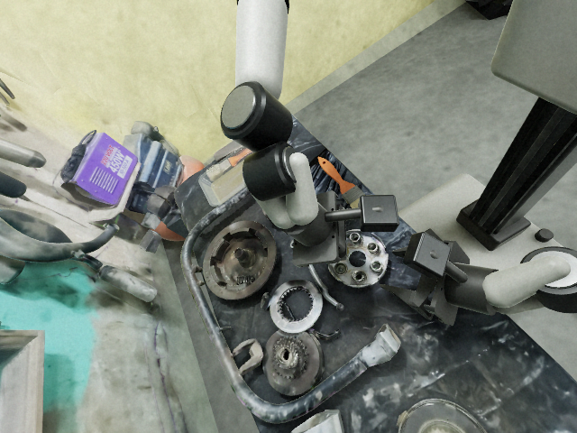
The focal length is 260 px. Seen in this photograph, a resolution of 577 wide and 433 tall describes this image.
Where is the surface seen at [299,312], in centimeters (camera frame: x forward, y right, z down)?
(46.7, 2.1, 17.5)

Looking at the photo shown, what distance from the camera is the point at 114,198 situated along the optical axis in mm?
1139

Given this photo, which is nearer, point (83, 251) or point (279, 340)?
point (279, 340)

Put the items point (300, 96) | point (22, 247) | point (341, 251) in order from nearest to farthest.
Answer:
point (341, 251)
point (22, 247)
point (300, 96)

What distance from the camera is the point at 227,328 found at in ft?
1.547

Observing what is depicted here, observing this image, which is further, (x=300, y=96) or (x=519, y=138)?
(x=300, y=96)

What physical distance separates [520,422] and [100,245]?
3.588ft

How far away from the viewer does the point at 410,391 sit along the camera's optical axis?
0.366 meters

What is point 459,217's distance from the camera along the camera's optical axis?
37.17 inches

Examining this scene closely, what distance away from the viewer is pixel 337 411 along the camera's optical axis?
362 millimetres

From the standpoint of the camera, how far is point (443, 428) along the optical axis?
1.107 feet

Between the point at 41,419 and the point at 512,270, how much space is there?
86.0 cm

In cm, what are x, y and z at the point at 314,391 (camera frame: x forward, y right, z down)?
(37.4, 3.8, 25.5)

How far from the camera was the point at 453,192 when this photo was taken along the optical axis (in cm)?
103.1

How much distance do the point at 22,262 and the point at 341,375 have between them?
0.881 meters

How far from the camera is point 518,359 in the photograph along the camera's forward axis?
34.5 cm

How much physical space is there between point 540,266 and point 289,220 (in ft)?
0.867
